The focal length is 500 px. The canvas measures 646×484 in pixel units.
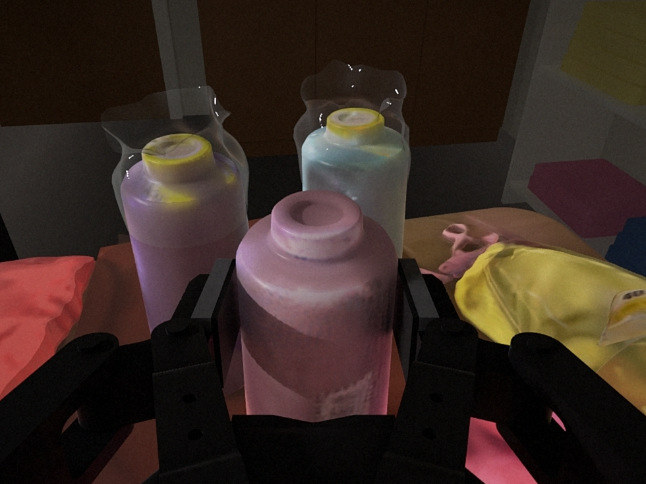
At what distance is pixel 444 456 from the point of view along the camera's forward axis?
7.9 cm

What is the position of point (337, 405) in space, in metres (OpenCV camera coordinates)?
(0.005, 0.050, 0.154)

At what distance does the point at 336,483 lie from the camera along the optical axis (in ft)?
0.266

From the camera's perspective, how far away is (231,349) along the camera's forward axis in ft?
0.478

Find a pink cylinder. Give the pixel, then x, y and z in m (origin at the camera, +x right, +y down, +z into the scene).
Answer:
(347, 281), at (0.007, 0.011, 0.134)

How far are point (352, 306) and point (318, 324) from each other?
0.034 feet

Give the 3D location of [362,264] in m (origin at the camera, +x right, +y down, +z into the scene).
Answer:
(0.011, 0.006, 0.139)

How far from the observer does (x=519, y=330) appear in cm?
26.2

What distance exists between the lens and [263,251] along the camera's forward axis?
0.468 feet

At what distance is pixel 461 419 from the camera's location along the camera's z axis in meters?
0.086

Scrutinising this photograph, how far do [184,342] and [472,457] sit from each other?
13.9cm

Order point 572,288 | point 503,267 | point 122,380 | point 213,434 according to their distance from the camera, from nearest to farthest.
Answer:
point 213,434
point 122,380
point 572,288
point 503,267

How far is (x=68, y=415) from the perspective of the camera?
0.323 ft

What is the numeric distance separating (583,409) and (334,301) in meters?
0.061

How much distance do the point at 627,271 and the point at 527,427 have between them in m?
0.226

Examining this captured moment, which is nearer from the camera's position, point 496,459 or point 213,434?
point 213,434

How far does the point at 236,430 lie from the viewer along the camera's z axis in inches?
3.61

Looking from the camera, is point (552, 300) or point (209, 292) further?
point (552, 300)
